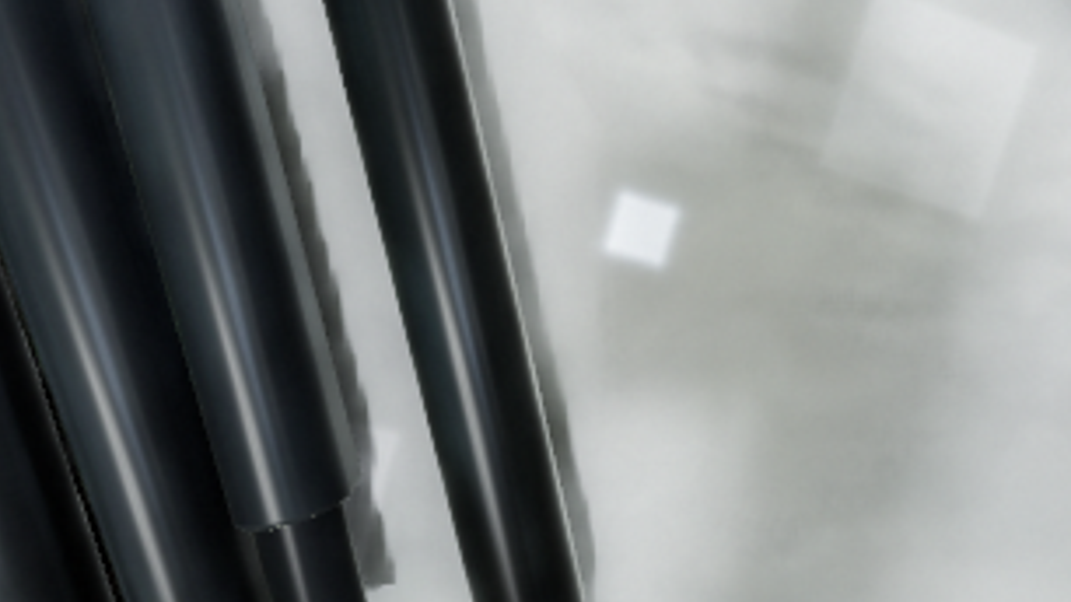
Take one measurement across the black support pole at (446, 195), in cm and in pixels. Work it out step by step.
Real span ≈ 2.8 cm
Edges: (374, 214), (493, 184)
Span in pixels = sqrt((493 - 374)^2 + (214 - 184)^2) = 123 px
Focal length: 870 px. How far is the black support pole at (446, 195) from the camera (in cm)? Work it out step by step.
Distance from the camera = focal length * real span / span in pixels = 870 * 2.8 / 123 = 19.8 cm
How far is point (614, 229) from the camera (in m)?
0.234
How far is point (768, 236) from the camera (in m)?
0.241
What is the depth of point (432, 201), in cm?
19.8
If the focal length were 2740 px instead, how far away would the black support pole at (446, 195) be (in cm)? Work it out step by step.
Distance from the camera = focal length * real span / span in pixels = 2740 * 2.8 / 123 = 62.4 cm
